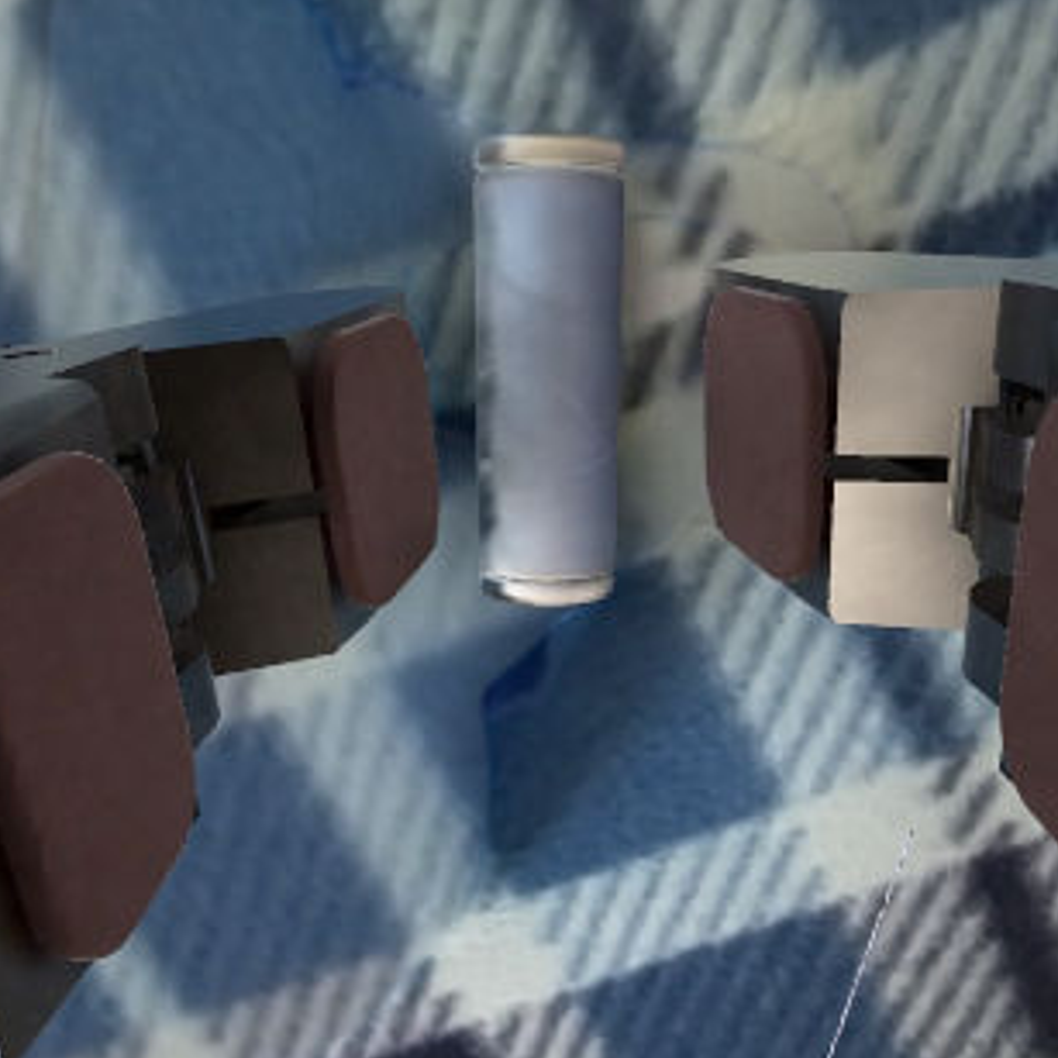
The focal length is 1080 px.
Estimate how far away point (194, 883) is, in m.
0.197
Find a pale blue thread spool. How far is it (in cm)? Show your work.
Location: (546, 318)
Endpoints: (547, 135), (547, 606)
Span in the image = 606 - 135 = 471 px
Physical span ~ 6.3 cm
Distance = focal length * physical span / span in the image = 1080 * 6.3 / 471 = 14.4 cm
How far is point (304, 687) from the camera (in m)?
0.186
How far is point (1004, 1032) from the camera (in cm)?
20.4
